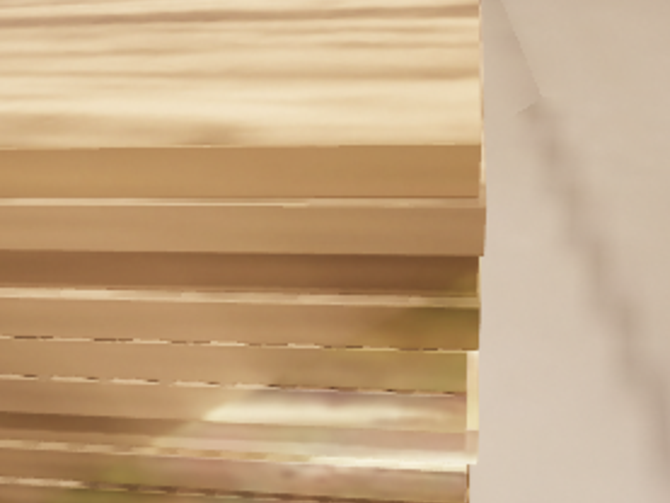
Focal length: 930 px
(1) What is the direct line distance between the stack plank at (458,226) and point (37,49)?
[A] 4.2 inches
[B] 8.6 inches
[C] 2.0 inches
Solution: A
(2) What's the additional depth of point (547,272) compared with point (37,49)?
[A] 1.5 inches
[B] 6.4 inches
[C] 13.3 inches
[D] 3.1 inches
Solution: C
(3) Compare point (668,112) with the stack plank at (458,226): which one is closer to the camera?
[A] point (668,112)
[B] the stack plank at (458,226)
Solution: B
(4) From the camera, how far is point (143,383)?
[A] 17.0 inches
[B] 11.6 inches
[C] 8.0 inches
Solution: C
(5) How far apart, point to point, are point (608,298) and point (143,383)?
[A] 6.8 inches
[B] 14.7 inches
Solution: B
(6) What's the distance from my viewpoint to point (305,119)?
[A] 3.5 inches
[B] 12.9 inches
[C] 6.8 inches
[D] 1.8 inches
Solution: C
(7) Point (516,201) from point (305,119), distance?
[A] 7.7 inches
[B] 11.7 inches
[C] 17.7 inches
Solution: C
